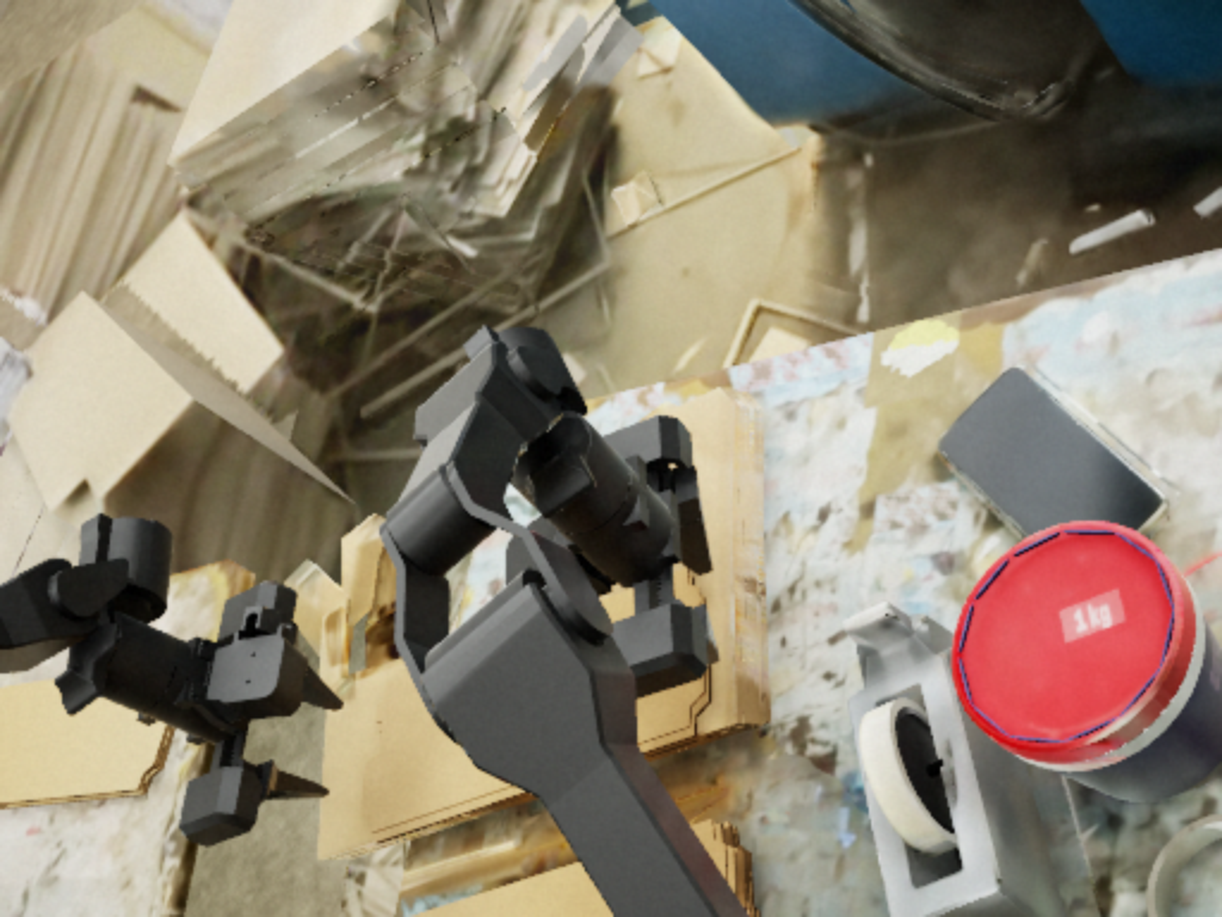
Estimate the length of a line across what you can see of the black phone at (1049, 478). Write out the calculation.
Real size ~ 7.5 cm
Edge pixels: (1011, 522), (1092, 430)
Size in pixels = sqrt((1092 - 1011)**2 + (522 - 430)**2) = 123 px
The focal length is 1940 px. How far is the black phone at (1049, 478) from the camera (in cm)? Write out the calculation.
Depth = focal length * real size / size in pixels = 1940 * 7.5 / 123 = 118.3 cm
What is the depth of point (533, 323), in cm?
281.5
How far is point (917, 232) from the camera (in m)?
2.412
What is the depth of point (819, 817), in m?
1.194
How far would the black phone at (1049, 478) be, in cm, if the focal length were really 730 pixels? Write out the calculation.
Depth = focal length * real size / size in pixels = 730 * 7.5 / 123 = 44.5 cm
